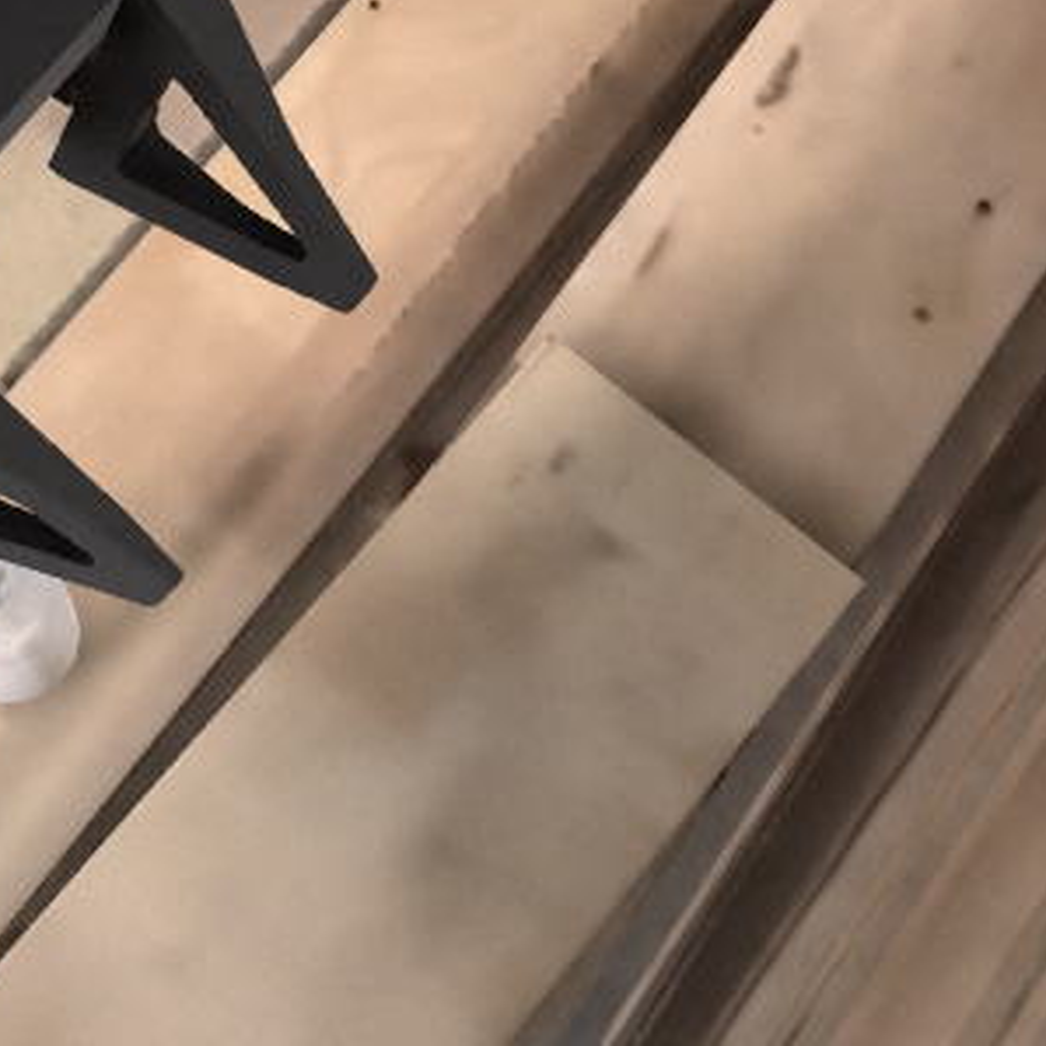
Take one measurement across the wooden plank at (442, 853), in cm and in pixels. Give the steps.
Real size ≈ 10.1 cm
Endpoints: (244, 680), (569, 965)
Size in pixels = sqrt((569 - 244)^2 + (965 - 680)^2) = 432 px
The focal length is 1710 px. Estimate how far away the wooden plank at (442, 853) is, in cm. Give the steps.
Distance = focal length * real size / size in pixels = 1710 * 10.1 / 432 = 40.0 cm
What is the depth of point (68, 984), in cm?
39.6
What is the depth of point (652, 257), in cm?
48.6
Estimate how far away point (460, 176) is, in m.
0.570
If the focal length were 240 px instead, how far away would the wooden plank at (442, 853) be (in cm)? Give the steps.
Distance = focal length * real size / size in pixels = 240 * 10.1 / 432 = 5.6 cm
